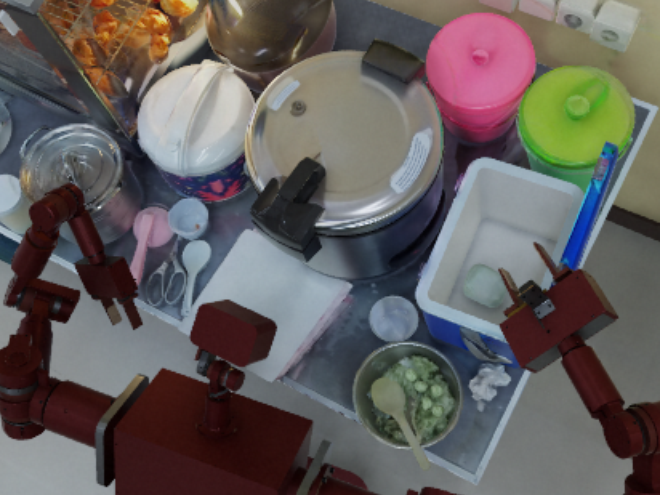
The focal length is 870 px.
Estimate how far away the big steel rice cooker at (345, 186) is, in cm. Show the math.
Actual size: about 47.2 cm
Opposite edges: (340, 51), (350, 280)
Apparent size = sqrt((350 - 340)^2 + (280 - 51)^2) = 229 px
Depth = focal length * actual size / apparent size = 870 * 47.2 / 229 = 179.3 cm
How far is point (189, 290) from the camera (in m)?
1.909
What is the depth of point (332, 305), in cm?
187.2
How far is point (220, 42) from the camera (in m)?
1.915
